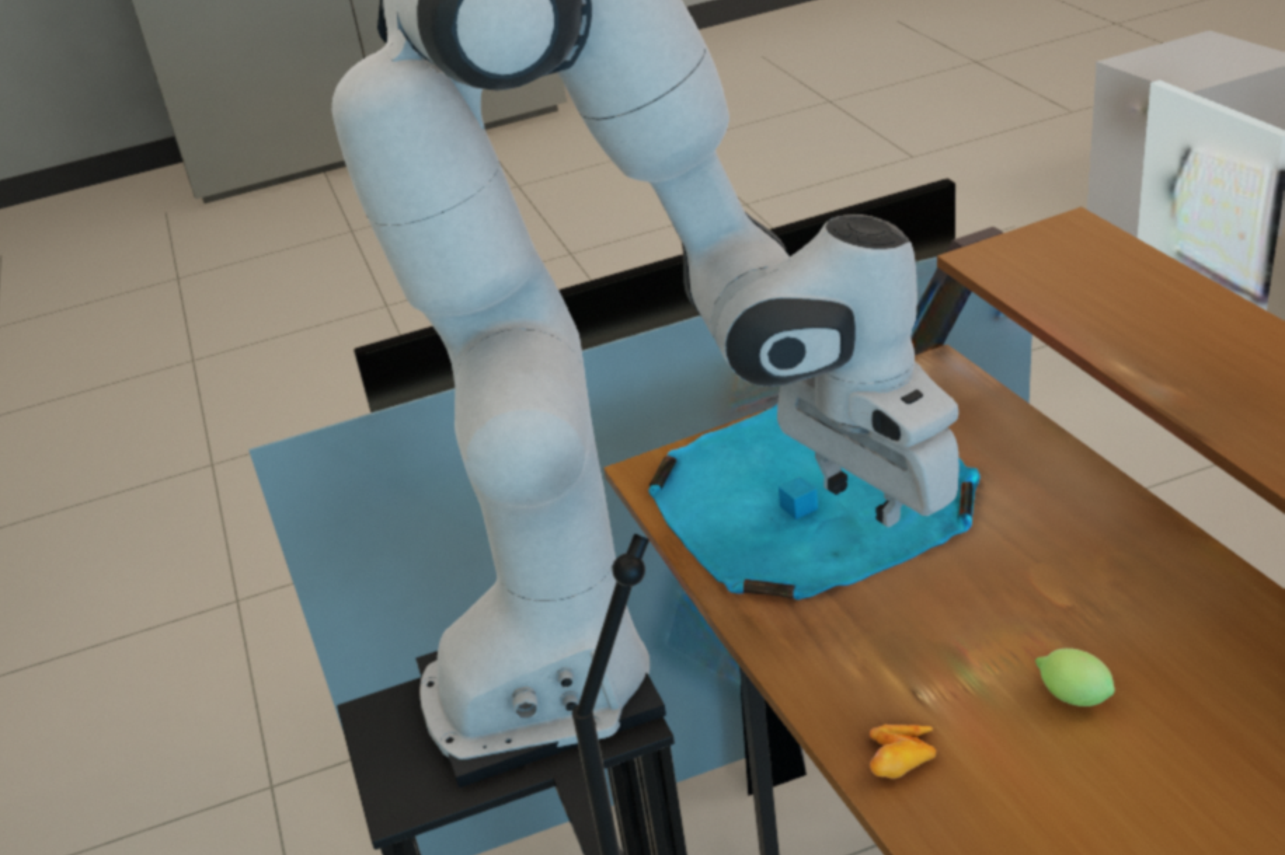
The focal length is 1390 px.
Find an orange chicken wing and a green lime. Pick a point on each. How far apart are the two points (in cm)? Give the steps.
Orange chicken wing: at (892, 736), depth ≈ 116.4 cm
Green lime: at (1069, 683), depth ≈ 115.7 cm
Offset in the image plane ≈ 15.2 cm
Depth offset = 116.4 − 115.7 = 0.7 cm
Total distance = √(offset in the image plane² + depth offset²) = √(15.2² + 0.7²) = 15.2 cm
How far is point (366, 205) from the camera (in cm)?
104.2
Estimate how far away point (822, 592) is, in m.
1.345
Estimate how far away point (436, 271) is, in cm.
104.9
